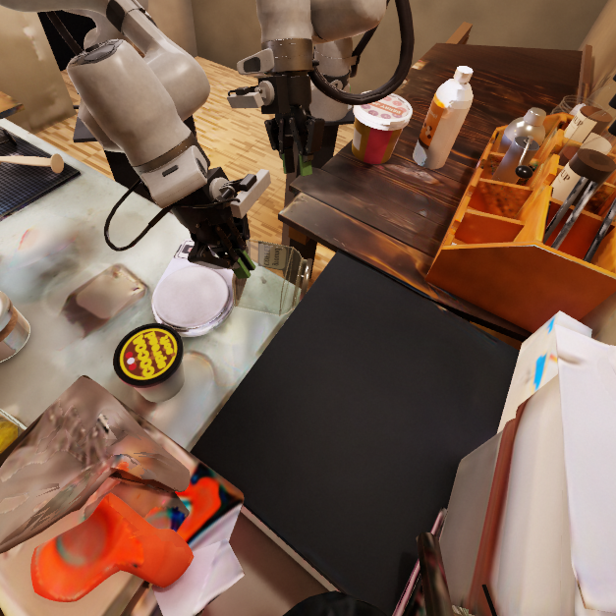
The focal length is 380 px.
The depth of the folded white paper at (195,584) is 17.5 inches.
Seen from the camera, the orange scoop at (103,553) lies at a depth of 16.8 inches.
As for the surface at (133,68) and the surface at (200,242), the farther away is the surface at (200,242).
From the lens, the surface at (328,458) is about 20.9 inches away.
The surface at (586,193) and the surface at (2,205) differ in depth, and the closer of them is the surface at (586,193).
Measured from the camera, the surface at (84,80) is 14.4 inches away.
